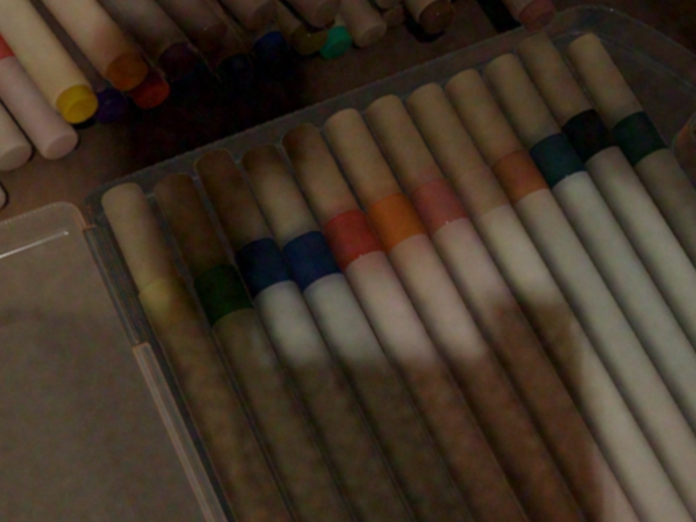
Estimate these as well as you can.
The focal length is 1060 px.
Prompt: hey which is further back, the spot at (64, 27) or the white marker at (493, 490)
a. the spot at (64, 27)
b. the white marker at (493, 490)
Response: a

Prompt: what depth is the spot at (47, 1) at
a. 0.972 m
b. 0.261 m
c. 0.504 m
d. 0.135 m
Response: b

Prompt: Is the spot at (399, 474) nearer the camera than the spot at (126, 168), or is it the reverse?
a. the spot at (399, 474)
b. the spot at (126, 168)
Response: a

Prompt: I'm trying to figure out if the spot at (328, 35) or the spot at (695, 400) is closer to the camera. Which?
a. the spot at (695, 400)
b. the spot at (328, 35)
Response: a

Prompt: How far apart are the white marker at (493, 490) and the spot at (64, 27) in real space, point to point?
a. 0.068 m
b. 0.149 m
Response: b

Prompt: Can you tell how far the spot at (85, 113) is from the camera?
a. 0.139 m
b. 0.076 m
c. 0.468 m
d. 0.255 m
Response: d

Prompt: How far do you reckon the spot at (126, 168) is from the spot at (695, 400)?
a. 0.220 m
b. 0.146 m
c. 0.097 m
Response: b

